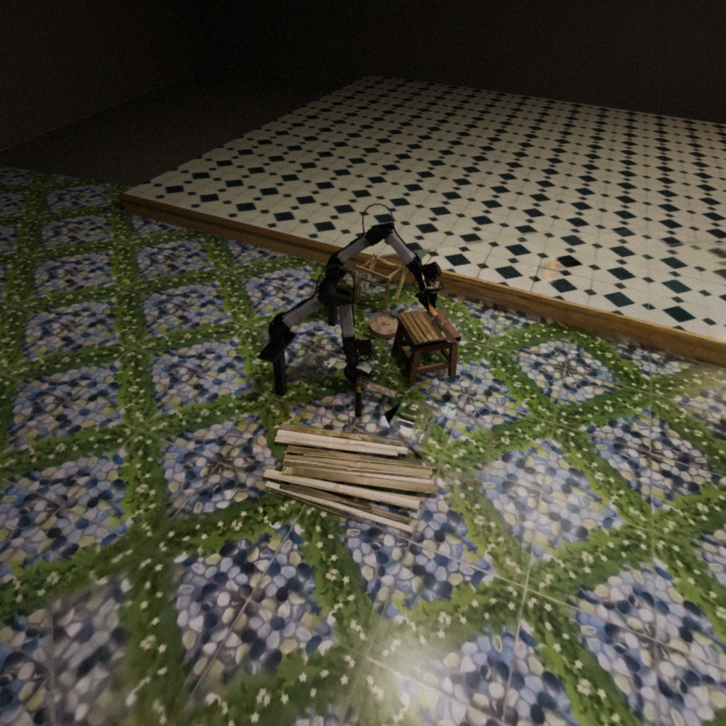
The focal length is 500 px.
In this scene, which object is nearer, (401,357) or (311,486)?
(311,486)

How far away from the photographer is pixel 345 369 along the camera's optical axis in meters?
2.336

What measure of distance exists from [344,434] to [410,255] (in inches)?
36.99

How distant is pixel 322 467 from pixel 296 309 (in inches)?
26.57

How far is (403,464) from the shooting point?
6.997 feet

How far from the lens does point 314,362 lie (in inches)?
102.87

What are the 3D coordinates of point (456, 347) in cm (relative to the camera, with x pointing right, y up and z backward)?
(46.0, 7.5, -247.4)

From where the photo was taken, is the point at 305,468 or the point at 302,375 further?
the point at 302,375

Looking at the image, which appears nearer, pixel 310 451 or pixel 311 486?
pixel 311 486

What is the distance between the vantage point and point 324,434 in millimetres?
2238

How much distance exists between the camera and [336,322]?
289.2 centimetres

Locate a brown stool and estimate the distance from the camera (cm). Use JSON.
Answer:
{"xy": [418, 351], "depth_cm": 240.9}

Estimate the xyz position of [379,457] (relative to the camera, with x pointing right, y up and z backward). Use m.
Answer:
(0.072, -0.409, -2.164)

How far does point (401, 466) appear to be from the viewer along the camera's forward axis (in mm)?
2122

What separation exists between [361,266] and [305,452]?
4.123 ft

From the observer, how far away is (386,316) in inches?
115.28

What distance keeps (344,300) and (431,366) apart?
66.7 centimetres

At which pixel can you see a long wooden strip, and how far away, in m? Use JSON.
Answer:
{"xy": [311, 473], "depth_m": 2.060}

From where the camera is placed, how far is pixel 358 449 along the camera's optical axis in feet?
7.127
